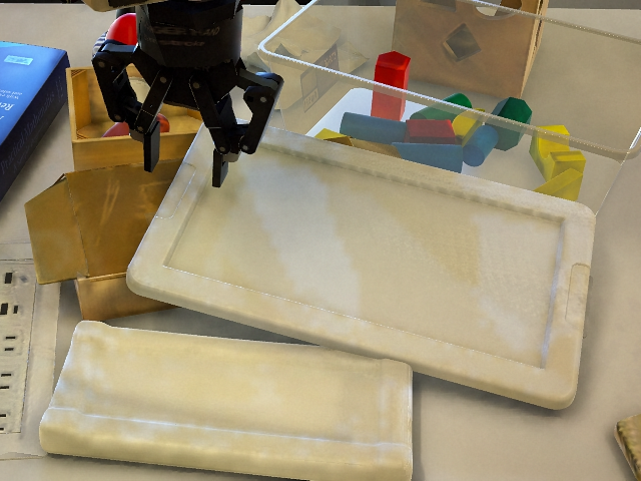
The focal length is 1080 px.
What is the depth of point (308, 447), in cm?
70.3
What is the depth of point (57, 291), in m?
0.856
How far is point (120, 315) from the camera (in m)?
0.832
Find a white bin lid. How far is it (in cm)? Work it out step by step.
Pixel: (416, 273)
Edges: (165, 195), (589, 312)
Size in pixels = √((589 - 165)² + (312 - 195)²) = 440 px
Real size ≈ 33.6 cm
Depth = focal length × real size / size in pixels = 1080 × 33.6 / 440 = 82.5 cm
